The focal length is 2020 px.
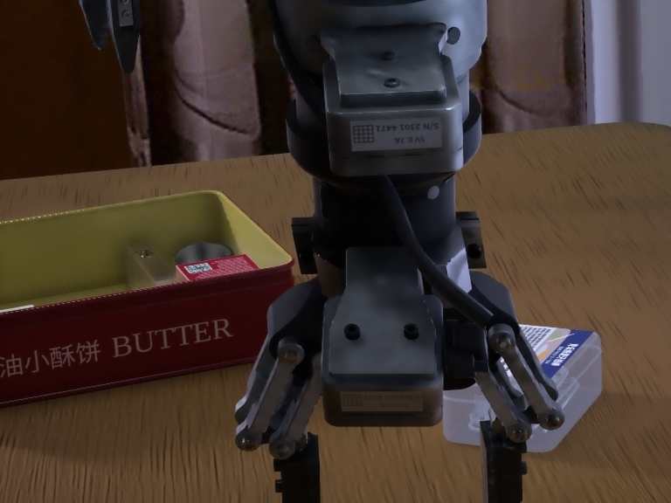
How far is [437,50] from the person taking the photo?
0.64 m

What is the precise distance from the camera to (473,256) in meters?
0.73

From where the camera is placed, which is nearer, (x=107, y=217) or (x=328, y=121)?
(x=328, y=121)

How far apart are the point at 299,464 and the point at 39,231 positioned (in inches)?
21.69

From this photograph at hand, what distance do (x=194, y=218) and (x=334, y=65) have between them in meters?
0.68

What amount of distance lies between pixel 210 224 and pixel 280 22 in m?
0.65

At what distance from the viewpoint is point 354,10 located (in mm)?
655

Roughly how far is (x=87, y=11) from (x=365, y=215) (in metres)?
0.79

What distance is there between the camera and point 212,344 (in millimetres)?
1154

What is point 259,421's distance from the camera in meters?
0.75

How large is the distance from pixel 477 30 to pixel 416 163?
3.03 inches

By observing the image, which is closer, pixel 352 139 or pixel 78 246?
pixel 352 139

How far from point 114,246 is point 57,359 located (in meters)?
0.19

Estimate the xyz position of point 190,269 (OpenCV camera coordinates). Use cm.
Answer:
(-8.4, 1.0, 118.1)

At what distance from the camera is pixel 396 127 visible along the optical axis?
61.6 centimetres

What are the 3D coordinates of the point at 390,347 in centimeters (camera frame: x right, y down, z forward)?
(1.9, 3.2, 67.8)

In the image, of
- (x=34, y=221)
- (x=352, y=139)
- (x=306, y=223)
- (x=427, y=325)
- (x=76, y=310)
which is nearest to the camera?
(x=352, y=139)

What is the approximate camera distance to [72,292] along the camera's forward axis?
1301mm

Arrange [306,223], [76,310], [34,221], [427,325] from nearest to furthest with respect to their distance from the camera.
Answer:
[427,325] < [306,223] < [76,310] < [34,221]

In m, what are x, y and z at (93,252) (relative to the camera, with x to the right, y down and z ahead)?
(-0.156, 0.001, 1.300)

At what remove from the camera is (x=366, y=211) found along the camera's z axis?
2.311 feet

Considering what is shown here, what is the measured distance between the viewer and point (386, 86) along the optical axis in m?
0.62
